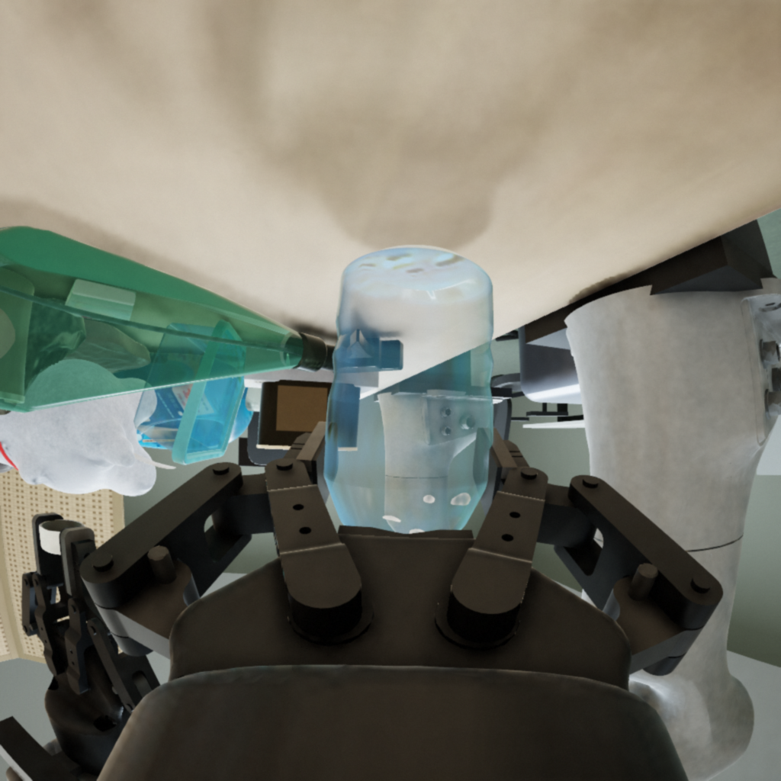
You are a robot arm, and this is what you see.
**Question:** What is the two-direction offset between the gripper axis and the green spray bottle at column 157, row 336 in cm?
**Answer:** In the plane normal to the approach direction, the tool must move to align with the green spray bottle at column 157, row 336 by 12.3 centimetres left and 4.3 centimetres up.

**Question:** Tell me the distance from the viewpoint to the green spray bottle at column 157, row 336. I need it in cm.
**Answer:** From the lens, the green spray bottle at column 157, row 336 is about 17.1 centimetres away.

